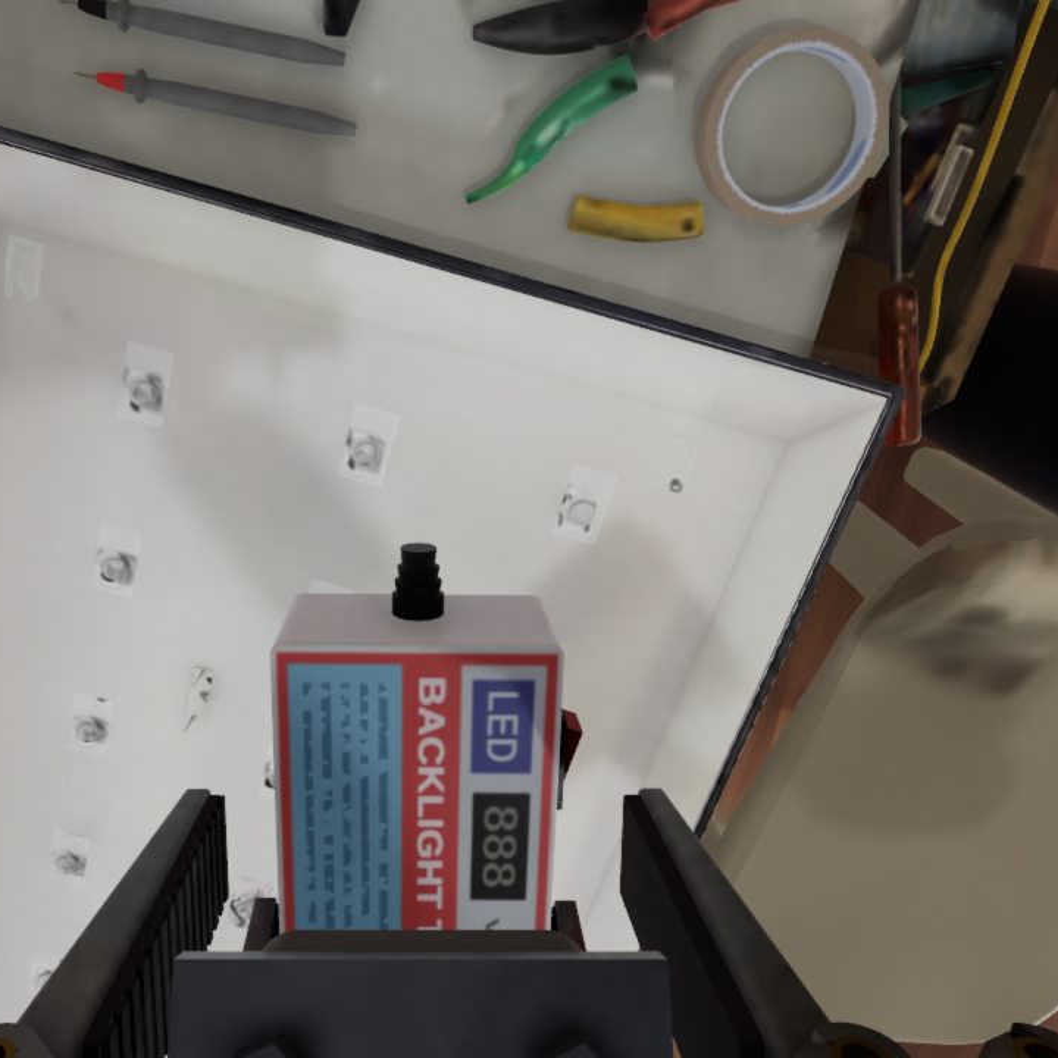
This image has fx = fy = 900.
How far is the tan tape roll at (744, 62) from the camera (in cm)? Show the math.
Real size ~ 9.0 cm
Edge pixels: (728, 62), (857, 190)
Apparent size = sqrt((857 - 728)**2 + (190 - 62)**2) = 182 px
Distance from the camera = focal length * real size / apparent size = 900 * 9.0 / 182 = 44.5 cm
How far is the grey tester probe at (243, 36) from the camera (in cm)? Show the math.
Real size ~ 12.8 cm
Edge pixels: (78, 7), (345, 54)
Apparent size = sqrt((345 - 78)**2 + (54 - 7)**2) = 271 px
Distance from the camera = focal length * real size / apparent size = 900 * 12.8 / 271 = 42.5 cm
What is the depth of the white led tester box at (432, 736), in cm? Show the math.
Real size ~ 6.3 cm
Edge pixels: (273, 739), (581, 734)
Apparent size = sqrt((581 - 273)**2 + (739 - 734)**2) = 308 px
Distance from the camera = focal length * real size / apparent size = 900 * 6.3 / 308 = 18.4 cm
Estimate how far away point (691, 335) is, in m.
0.46
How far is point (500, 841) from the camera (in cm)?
18.1
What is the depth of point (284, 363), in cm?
49.6
